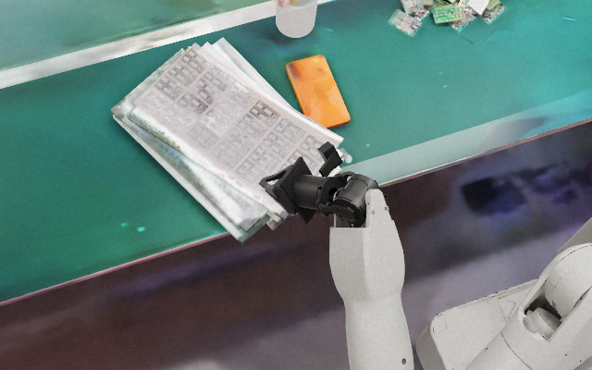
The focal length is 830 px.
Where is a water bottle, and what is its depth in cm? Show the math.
Location: (286, 20)
Opposite edges: (275, 18), (315, 18)
Apparent size = 315 - 275 = 40 px
Real size ≈ 8.4 cm
Distance from the camera = focal length · real size / apparent size = 830 · 8.4 / 40 = 174.3 cm
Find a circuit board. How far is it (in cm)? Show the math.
Location: (451, 15)
Opposite edges: (433, 16), (463, 10)
Apparent size = √((463 - 433)² + (16 - 10)²) = 31 px
Real size ≈ 6.6 cm
Distance from the camera = focal length · real size / apparent size = 830 · 6.6 / 31 = 176.7 cm
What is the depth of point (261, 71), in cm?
173.9
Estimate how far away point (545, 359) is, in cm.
122.8
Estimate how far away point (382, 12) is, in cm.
182.0
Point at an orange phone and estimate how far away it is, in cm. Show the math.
Location: (317, 85)
Opposite edges: (298, 100), (336, 85)
Apparent size = √((336 - 298)² + (100 - 85)²) = 41 px
Real size ≈ 8.7 cm
Distance from the camera = focal length · real size / apparent size = 830 · 8.7 / 41 = 176.1 cm
